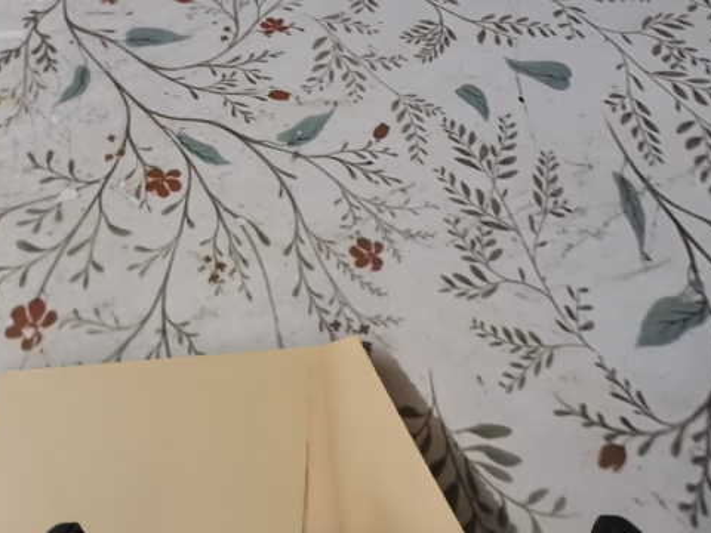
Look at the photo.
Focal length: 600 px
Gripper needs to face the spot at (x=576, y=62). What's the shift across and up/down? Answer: right by 11.8 cm, up by 2.9 cm
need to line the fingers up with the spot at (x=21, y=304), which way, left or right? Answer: left
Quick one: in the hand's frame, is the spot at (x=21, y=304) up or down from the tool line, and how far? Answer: down by 3.5 cm
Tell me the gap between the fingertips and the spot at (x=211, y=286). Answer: roughly 14.2 cm
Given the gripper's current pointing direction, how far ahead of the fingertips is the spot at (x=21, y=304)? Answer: roughly 12.4 cm
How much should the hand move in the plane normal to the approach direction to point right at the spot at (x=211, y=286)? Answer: left by 4.4 cm, down by 3.2 cm
